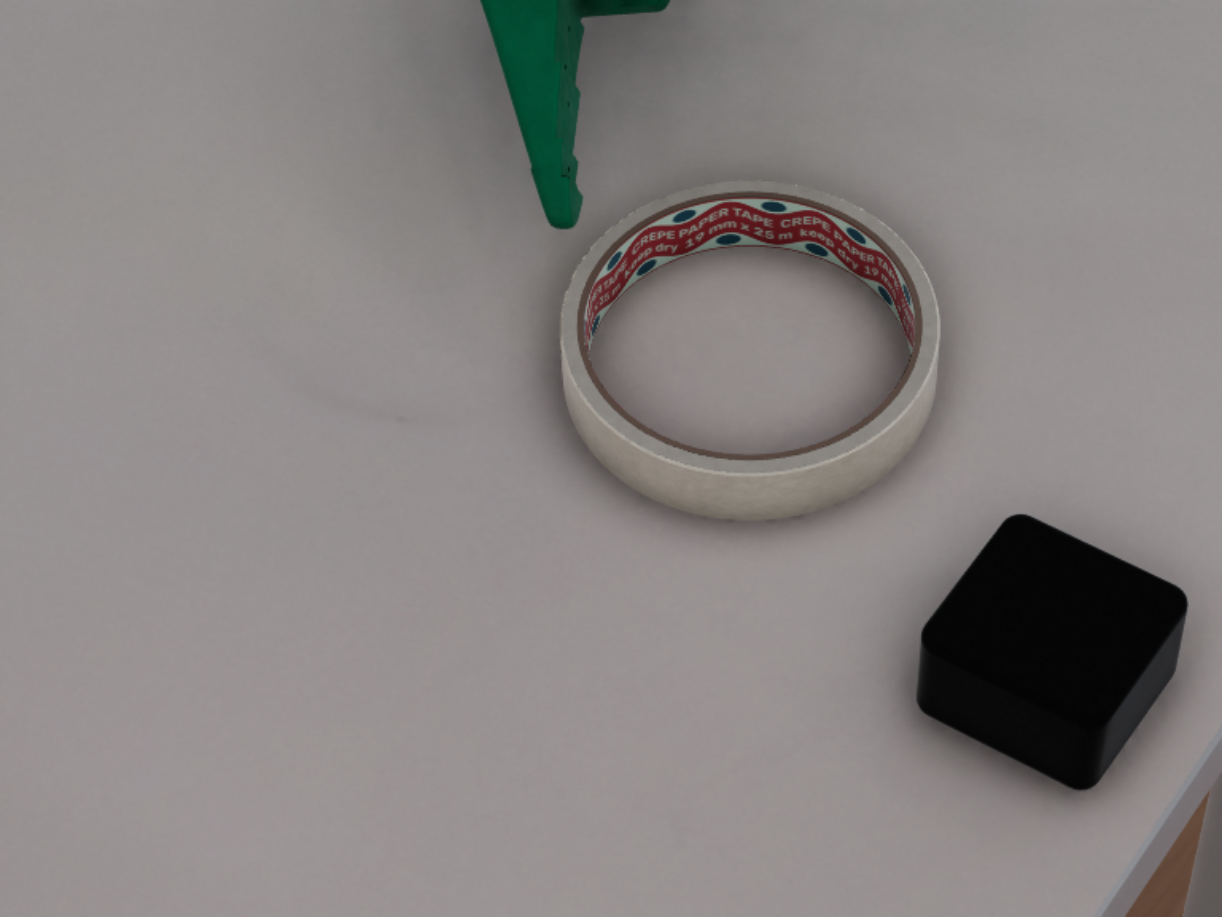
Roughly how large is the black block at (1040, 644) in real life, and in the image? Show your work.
Physical size ~ 5.3 cm
Edge pixels: (946, 597), (1153, 702)
Size in pixels = sqrt((1153 - 946)**2 + (702 - 597)**2) = 232 px
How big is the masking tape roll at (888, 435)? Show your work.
Physical size ~ 9.0 cm
Edge pixels: (560, 351), (938, 351)
Size in pixels = 938 - 560 = 378 px
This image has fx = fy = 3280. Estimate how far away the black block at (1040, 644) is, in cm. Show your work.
Depth = focal length * physical size / size in pixels = 3280 * 5.3 / 232 = 74.9 cm
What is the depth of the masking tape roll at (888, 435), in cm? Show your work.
Depth = focal length * physical size / size in pixels = 3280 * 9.0 / 378 = 78.1 cm
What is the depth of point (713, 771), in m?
0.73
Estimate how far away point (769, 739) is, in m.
0.74
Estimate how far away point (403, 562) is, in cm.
77.0
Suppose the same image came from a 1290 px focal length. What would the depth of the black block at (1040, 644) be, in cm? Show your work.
Depth = focal length * physical size / size in pixels = 1290 * 5.3 / 232 = 29.5 cm
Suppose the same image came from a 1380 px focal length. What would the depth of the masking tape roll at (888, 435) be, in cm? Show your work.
Depth = focal length * physical size / size in pixels = 1380 * 9.0 / 378 = 32.9 cm
